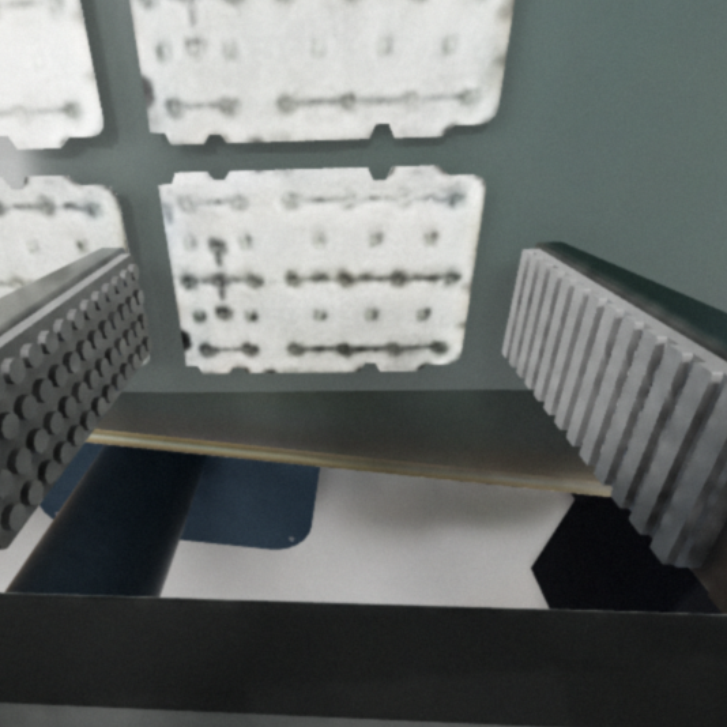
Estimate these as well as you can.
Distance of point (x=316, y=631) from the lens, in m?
0.022 m
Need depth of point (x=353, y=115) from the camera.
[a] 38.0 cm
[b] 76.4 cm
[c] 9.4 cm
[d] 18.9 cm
[c]
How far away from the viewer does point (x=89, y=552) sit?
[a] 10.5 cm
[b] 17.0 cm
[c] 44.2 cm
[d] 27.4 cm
[c]
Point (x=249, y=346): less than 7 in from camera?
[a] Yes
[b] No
[a]
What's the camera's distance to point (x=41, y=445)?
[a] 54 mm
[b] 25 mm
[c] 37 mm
[a]
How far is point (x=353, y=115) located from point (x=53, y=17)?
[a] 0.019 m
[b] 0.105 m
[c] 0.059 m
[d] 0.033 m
[c]
